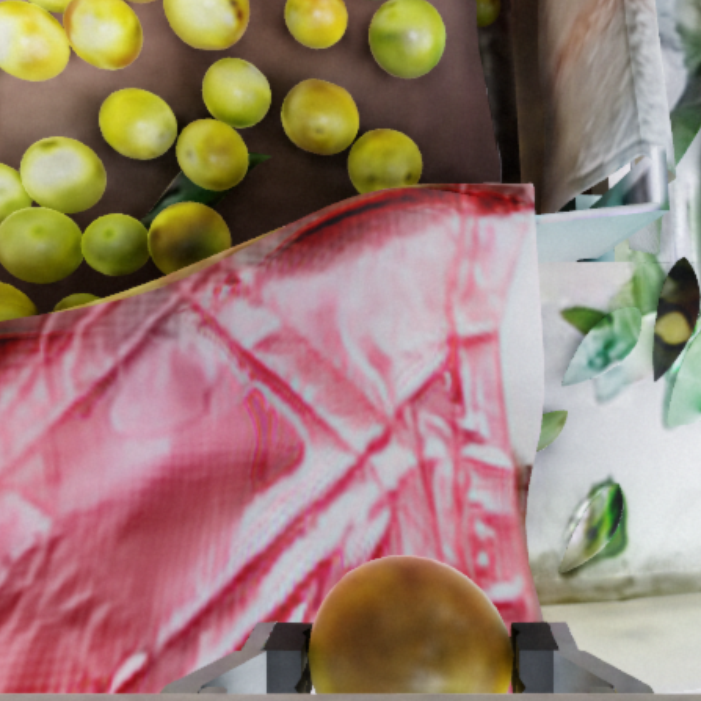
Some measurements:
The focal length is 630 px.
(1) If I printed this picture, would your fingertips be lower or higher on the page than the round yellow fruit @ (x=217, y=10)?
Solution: Lower.
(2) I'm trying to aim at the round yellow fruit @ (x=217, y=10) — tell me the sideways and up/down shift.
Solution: Left 9.9 centimeters and up 23.8 centimeters.
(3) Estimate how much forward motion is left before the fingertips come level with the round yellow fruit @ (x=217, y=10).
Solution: About 13.5 centimeters.
